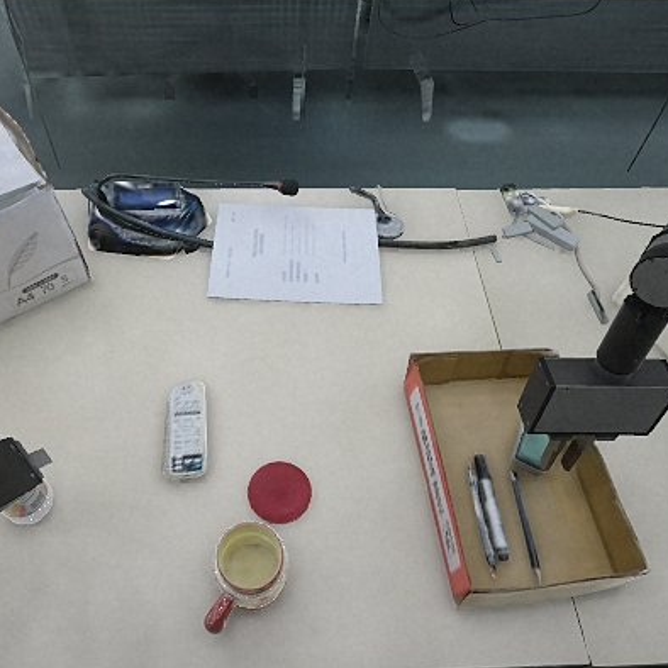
Input: So how far away from us is point (22,180) in this picture? Reply in plain English.
Output: Looks like 830 mm.
Input: Compute the depth of point (102,217) in camera coordinates. Reply in plain English.
Output: About 1060 mm.
Input: which is deeper point (567,421) or the white paper sheet seen at (270,263)
Reply in plain English.
Output: The white paper sheet seen at (270,263), I'd say.
